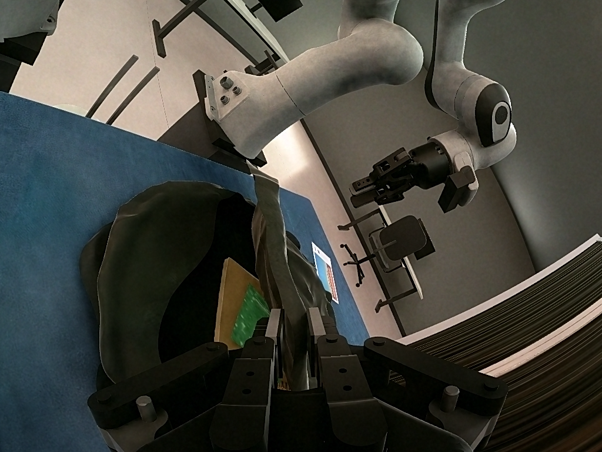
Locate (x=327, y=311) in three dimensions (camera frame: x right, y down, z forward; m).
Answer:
(0.048, 0.151, 0.485)

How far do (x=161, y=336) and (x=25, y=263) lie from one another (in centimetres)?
13.1

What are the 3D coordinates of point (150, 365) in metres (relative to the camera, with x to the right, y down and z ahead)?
(-0.103, 0.095, 0.157)

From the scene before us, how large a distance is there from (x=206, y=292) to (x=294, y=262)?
0.160m

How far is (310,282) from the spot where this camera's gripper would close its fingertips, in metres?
0.307

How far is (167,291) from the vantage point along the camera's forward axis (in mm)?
204

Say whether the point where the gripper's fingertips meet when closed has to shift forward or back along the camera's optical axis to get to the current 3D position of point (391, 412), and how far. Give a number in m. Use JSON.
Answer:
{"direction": "back", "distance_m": 0.082}

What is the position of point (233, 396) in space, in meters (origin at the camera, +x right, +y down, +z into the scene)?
(-0.018, 0.045, 0.064)

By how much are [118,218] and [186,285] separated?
10.4 cm

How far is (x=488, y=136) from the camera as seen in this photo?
1.216 feet

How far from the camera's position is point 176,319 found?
238 millimetres

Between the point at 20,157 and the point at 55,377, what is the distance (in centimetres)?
17.7

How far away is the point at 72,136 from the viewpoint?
208 millimetres

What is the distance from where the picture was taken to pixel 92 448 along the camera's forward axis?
11.0 cm

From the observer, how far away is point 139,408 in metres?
0.061

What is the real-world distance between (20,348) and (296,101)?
507 mm

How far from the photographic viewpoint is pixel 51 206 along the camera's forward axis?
0.552 ft

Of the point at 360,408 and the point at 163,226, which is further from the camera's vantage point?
the point at 163,226

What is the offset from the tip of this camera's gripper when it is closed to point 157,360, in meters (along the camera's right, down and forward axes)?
(-0.096, 0.038, 0.019)

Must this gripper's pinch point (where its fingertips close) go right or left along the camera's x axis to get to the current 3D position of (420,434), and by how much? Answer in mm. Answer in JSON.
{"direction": "right", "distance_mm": 32}

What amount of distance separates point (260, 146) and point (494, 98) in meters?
0.434

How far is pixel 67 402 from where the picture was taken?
115mm

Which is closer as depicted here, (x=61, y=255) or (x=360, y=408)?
(x=360, y=408)

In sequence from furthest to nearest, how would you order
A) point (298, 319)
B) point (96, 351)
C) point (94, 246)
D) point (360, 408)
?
point (94, 246), point (96, 351), point (298, 319), point (360, 408)

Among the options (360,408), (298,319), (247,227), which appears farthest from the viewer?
(247,227)

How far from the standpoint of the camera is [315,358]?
0.357 ft
